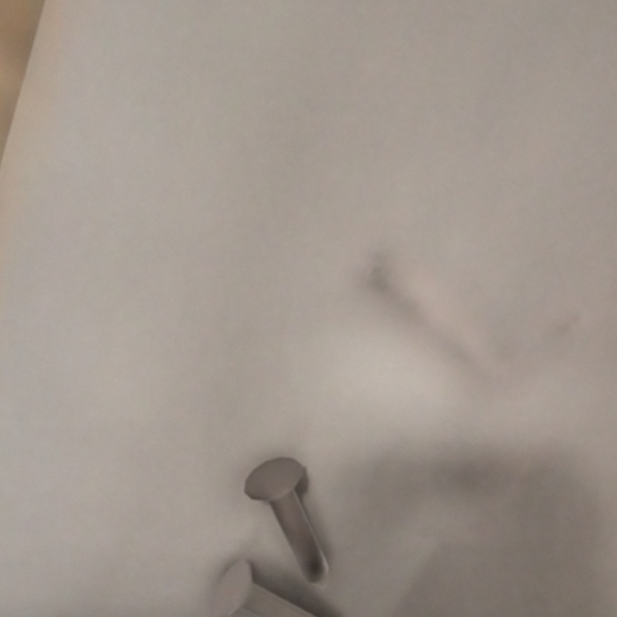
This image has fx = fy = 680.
> How far from the spot at pixel (192,332) is the spot at pixel (219,454)?
A: 0.8 in
B: 1.6 in
C: 0.4 in
D: 0.2 in
A
> How far is the spot at pixel (602,217) from where the picture was taken?
A: 3.7 in
B: 8.1 in
C: 37.8 in
D: 17.5 in
A
> What distance is there between the spot at pixel (526,503) and the spot at pixel (283,35)?
A: 8.4 in
B: 3.2 in
C: 5.1 in
B
> How far into the scene is the spot at pixel (192,332), counting from the camera?
A: 3.9 in
B: 2.6 in
A
